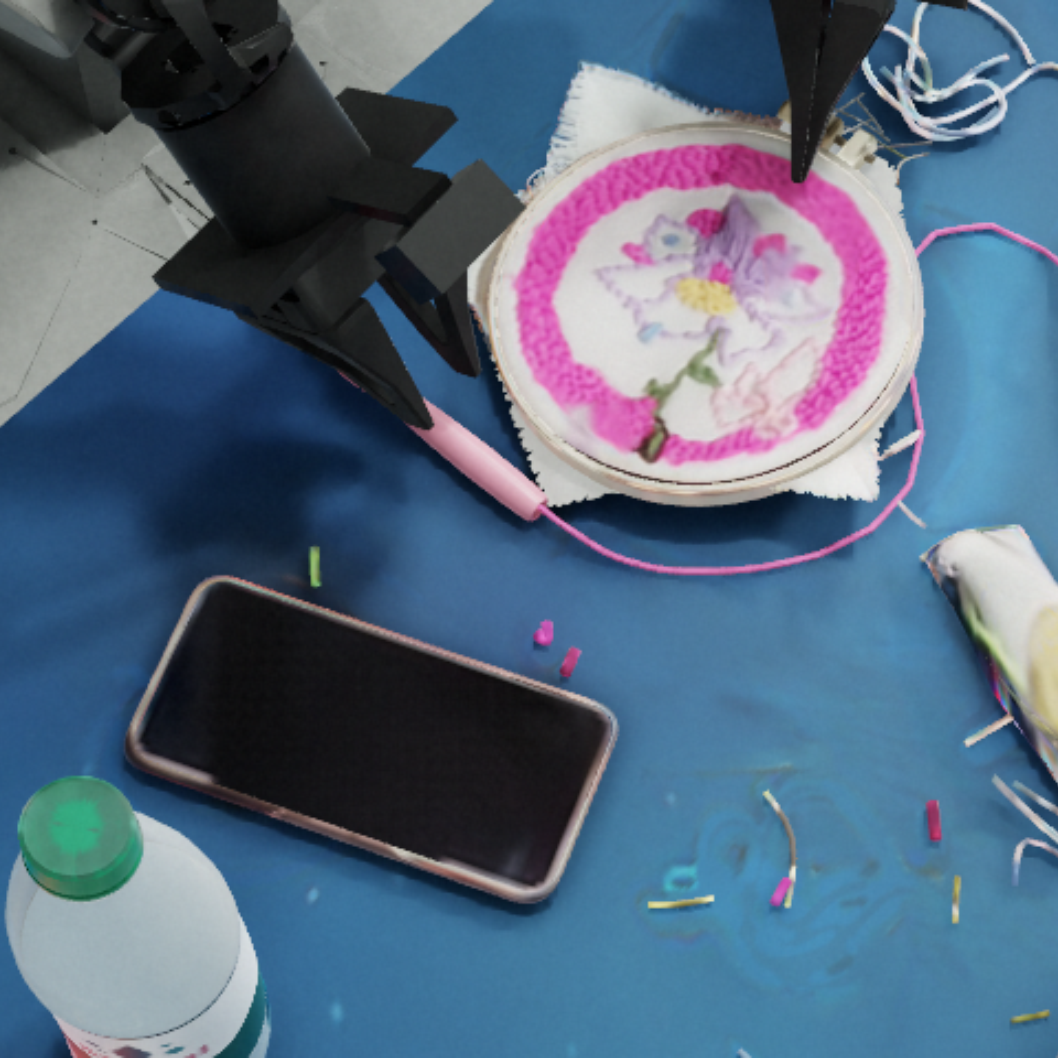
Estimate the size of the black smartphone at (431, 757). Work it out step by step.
Real size ≈ 16.4 cm
Endpoints: (158, 662), (588, 813)
Size in the image = √((588 - 158)² + (813 - 662)²) = 456 px
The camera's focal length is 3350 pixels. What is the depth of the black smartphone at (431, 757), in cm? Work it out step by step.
Depth = focal length × real size / size in the image = 3350 × 16.4 / 456 = 120.5 cm
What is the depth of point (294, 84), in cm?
112.2
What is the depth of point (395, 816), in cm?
117.6
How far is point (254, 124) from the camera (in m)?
1.11
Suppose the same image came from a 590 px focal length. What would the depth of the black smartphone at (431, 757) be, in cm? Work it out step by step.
Depth = focal length × real size / size in the image = 590 × 16.4 / 456 = 21.2 cm
